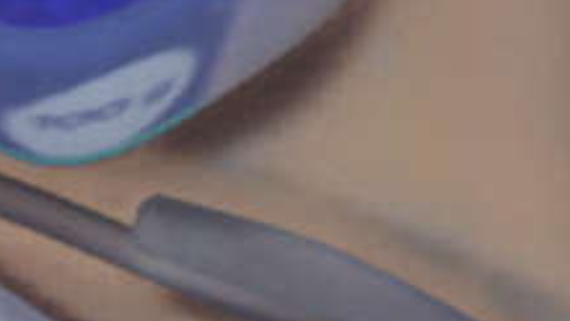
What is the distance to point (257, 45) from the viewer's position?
395 millimetres

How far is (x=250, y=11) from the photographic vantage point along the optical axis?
380 millimetres

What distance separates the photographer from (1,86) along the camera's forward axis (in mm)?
372

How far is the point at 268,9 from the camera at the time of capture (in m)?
0.384

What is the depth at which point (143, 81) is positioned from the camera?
14.92 inches

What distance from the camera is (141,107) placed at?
0.388m

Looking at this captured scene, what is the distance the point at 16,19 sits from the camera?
1.168ft

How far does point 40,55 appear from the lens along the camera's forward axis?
0.362m

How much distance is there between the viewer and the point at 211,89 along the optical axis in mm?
399
